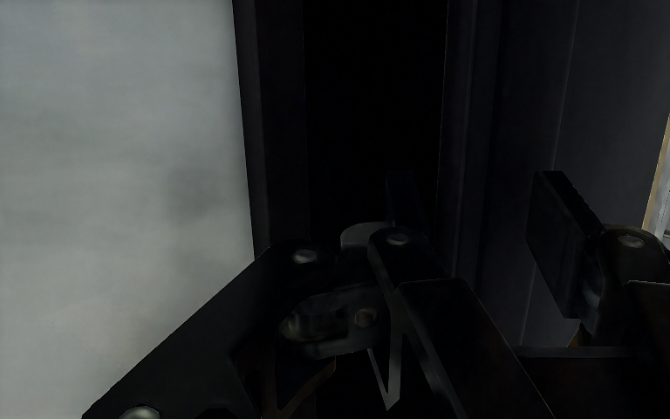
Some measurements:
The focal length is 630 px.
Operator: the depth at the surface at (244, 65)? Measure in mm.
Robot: Around 138 mm.
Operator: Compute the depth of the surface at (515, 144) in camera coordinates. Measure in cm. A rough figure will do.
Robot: Around 17 cm.
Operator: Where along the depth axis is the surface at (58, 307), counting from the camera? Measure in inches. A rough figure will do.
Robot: Around 5 in.
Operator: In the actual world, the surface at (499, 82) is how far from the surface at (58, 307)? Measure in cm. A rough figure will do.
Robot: Around 11 cm.
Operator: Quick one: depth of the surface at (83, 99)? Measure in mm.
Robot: Around 111 mm.
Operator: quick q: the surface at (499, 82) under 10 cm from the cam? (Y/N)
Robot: N.
